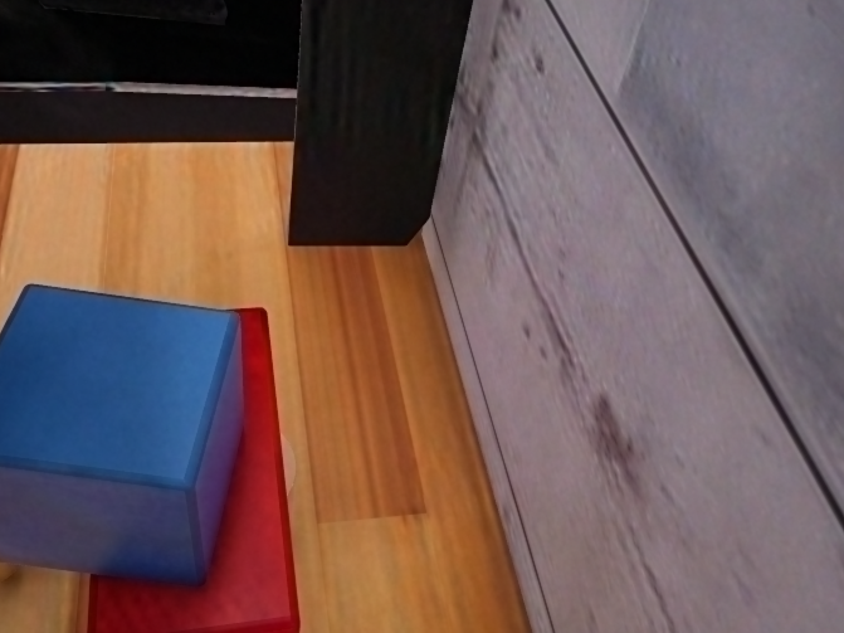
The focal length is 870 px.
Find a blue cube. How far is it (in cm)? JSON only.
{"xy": [147, 467], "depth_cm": 10.5}
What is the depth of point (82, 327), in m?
0.118
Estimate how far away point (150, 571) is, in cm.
12.2
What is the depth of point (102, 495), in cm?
10.7
